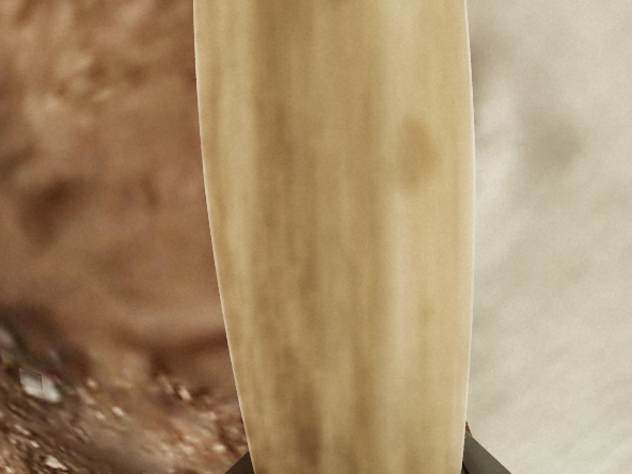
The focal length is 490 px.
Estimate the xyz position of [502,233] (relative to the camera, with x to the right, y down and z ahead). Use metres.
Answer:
(0.047, -0.001, 0.118)

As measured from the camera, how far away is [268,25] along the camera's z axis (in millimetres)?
43

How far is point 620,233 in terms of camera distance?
115mm

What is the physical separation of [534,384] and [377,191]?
12.2 centimetres

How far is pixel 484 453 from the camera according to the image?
76 mm

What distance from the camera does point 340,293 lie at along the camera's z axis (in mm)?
48

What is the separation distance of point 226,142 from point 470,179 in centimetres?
2.7

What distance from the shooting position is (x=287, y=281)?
4.9 cm

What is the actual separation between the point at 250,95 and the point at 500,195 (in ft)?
0.282

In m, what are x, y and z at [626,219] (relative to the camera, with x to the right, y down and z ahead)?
(0.083, -0.006, 0.114)

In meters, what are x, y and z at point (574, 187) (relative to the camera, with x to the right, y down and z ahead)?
(0.065, -0.014, 0.112)

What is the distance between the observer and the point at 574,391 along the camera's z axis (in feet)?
0.453

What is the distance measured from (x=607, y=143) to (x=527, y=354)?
0.216ft

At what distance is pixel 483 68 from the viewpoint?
0.102 metres

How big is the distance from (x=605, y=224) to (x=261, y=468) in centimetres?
10.6

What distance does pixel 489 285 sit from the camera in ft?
0.408

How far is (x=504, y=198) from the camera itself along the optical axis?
0.375 feet

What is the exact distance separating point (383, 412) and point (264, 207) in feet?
0.086
